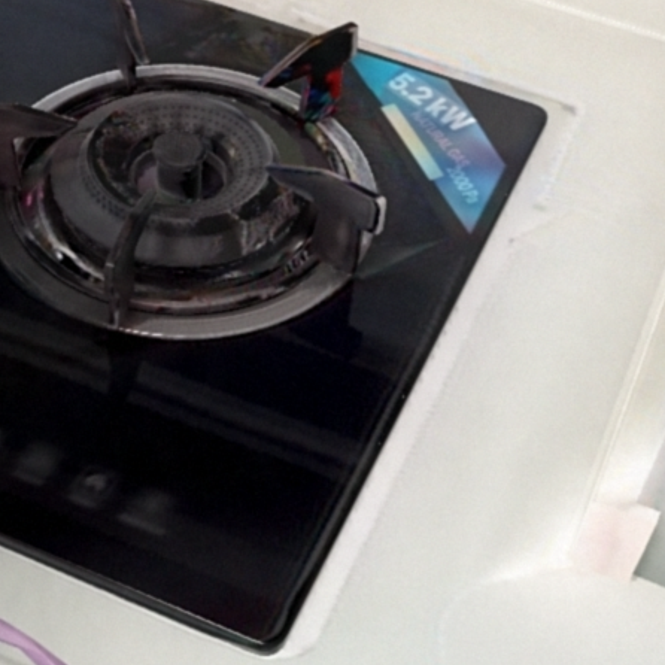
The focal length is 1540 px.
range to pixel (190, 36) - 0.943 metres
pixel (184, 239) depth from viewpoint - 0.799 metres
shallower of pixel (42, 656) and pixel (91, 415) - pixel (42, 656)
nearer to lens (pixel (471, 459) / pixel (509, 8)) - pixel (471, 459)
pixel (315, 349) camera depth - 0.783 metres
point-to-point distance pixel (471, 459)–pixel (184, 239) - 0.186 metres
